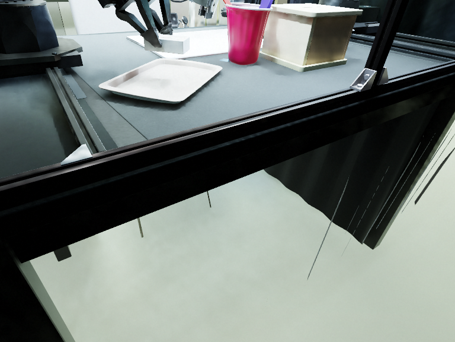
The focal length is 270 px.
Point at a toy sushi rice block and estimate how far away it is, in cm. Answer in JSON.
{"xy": [170, 42], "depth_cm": 45.3}
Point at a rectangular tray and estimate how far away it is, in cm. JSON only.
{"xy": [163, 83], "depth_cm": 48.7}
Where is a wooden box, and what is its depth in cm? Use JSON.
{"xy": [299, 46], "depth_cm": 57.4}
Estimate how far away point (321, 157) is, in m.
1.197
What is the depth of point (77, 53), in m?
0.513
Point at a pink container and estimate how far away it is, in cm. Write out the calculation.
Position in the image: (250, 27)
Endpoints: (243, 65), (248, 3)
Span in pixels = √((248 - 243)² + (65 - 3)²) = 62 px
Physical span ≈ 13.9 cm
Distance = focal length × physical span / span in pixels = 270 × 13.9 / 62 = 60.5 cm
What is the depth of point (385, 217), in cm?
106.2
